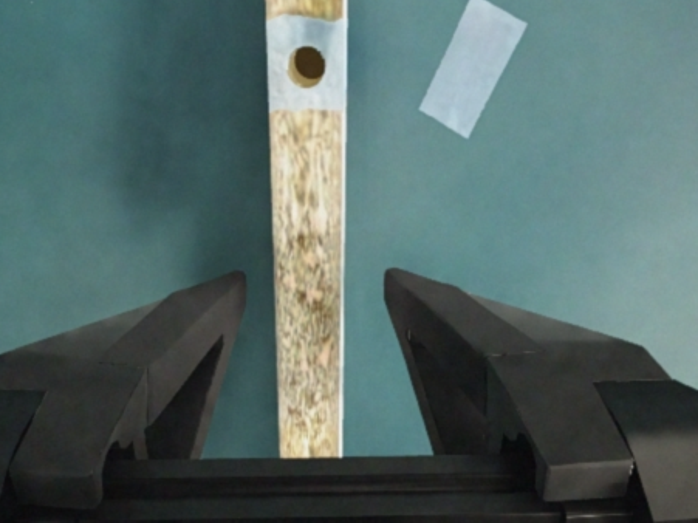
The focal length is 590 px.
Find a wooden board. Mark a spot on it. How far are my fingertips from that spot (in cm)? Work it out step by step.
Where the fingertips would meet: at (315, 288), depth ~ 16.3 cm
Wooden board: at (297, 93), depth ~ 12.3 cm
Forward = object depth - fingertip depth = 12.3 - 16.3 = -4.0 cm
Right of the fingertips ~ -0.5 cm
Down from the fingertips ~ -4.5 cm
Total distance = sqrt(forward**2 + right**2 + down**2) = sqrt((-4.0)**2 + (-0.5)**2 + (-4.5)**2) = 6.0 cm
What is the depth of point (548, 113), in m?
0.171
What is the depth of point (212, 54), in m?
0.173
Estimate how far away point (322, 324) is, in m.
0.140
